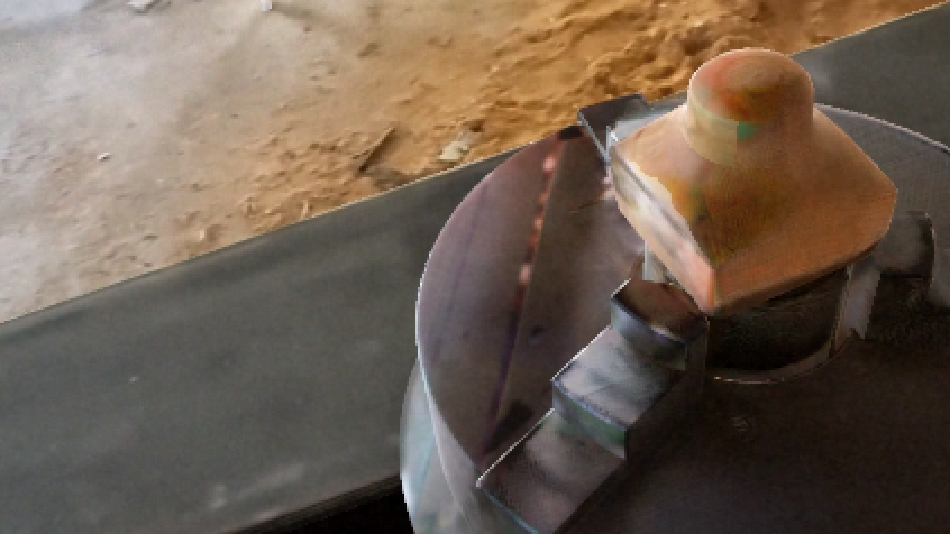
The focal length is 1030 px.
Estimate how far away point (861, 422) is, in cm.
25.0
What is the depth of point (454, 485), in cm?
29.2
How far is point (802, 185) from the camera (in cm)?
23.4
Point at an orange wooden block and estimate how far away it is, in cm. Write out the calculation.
Pixel: (704, 207)
Edges: (660, 257), (833, 122)
Apparent size = √((833 − 660)² + (257 − 122)²) = 219 px
Physical size ≈ 5.2 cm
Depth = focal length × physical size ÷ apparent size = 1030 × 5.2 ÷ 219 = 24.5 cm
